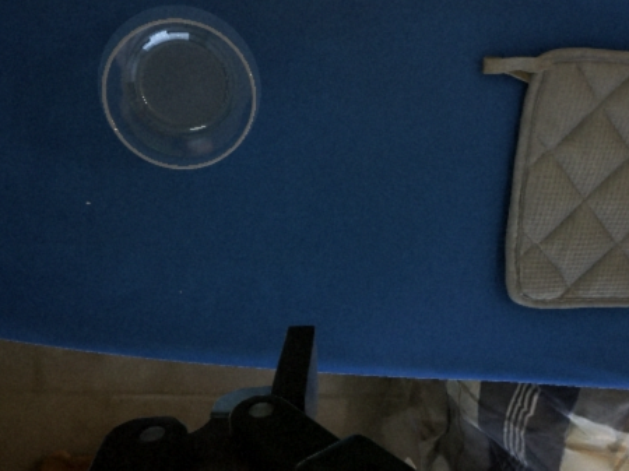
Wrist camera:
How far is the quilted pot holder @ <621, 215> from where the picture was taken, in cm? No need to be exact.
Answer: 47 cm
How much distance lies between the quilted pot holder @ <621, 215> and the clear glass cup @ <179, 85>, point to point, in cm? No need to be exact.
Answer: 35 cm
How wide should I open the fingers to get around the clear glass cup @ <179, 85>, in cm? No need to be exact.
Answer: 8 cm
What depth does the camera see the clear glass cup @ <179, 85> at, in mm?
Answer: 370 mm
